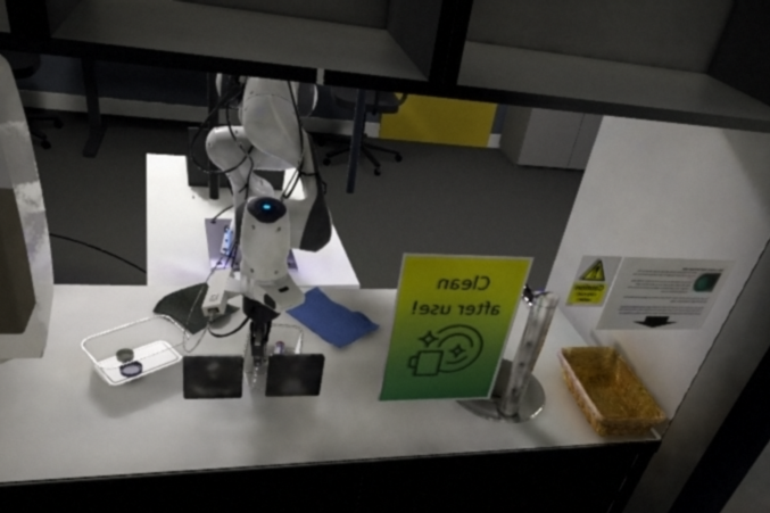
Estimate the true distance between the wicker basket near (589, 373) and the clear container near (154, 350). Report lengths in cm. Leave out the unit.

96

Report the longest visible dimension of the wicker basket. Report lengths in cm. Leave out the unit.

24

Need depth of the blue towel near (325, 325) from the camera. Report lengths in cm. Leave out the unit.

148

